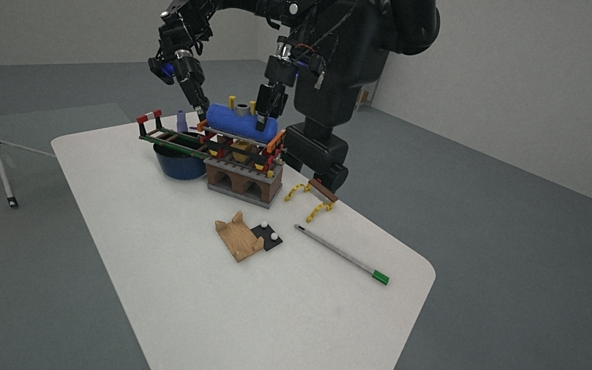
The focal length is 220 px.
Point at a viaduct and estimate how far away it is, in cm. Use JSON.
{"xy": [248, 185], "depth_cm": 69.4}
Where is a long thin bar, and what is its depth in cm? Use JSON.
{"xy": [367, 269], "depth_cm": 54.6}
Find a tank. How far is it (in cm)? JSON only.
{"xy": [223, 116], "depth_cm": 55.8}
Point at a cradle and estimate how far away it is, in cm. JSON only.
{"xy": [244, 242], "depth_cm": 56.1}
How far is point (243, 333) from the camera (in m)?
0.41
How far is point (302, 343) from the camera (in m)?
0.41
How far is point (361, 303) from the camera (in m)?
0.49
